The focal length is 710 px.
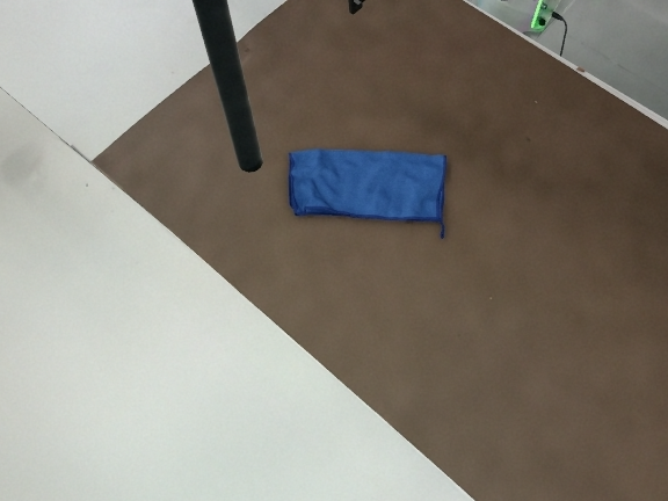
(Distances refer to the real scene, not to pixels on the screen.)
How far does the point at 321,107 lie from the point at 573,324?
2.083ft

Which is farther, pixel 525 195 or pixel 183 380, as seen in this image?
pixel 525 195

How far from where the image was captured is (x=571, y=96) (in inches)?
55.62

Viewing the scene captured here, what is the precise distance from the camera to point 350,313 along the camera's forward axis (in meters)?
1.227

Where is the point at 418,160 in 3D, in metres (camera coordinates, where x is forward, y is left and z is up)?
(1.350, -0.160, 0.171)

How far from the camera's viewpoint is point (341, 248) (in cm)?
128.2

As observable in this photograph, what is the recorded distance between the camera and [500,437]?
112.6cm

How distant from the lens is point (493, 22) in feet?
4.932

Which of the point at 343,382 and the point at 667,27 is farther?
the point at 667,27

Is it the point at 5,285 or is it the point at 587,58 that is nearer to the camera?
the point at 5,285

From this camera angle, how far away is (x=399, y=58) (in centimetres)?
146.8

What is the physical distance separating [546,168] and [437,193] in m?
0.218

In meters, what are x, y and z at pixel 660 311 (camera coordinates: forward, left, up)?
(1.209, -0.563, -0.105)

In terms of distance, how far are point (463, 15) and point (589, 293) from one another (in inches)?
26.25

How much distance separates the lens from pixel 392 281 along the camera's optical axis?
1251mm

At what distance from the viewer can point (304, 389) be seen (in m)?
1.175

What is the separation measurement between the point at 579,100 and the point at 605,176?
0.594 ft

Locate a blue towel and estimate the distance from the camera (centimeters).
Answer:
(327,191), 132.3 centimeters
